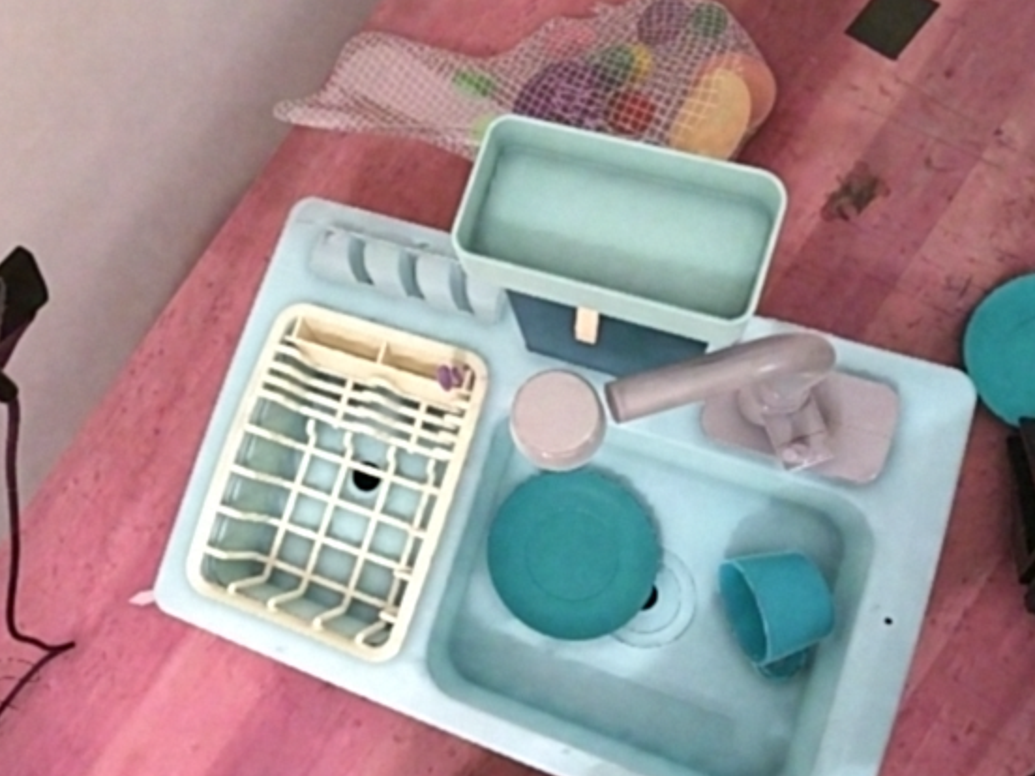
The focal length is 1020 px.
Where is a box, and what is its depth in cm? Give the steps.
Pixel: (647, 268)
Endpoints: (455, 220), (761, 289)
Size in pixels = √((761 - 455)² + (289 - 220)²) = 314 px
True size ≈ 11.5 cm
Distance = focal length · true size / size in pixels = 1020 · 11.5 / 314 = 37.4 cm
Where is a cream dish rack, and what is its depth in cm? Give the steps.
Pixel: (387, 360)
Endpoints: (287, 625), (387, 326)
Size in pixels = √((387 - 287)² + (625 - 326)²) = 315 px
True size ≈ 18.0 cm
Distance = focal length · true size / size in pixels = 1020 · 18.0 / 315 = 58.3 cm
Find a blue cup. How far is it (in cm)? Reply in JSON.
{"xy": [790, 617], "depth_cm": 52.4}
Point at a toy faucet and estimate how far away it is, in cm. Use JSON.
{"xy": [848, 417], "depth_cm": 52.3}
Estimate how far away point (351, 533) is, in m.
0.64
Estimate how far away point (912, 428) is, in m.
0.52
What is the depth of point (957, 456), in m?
0.52
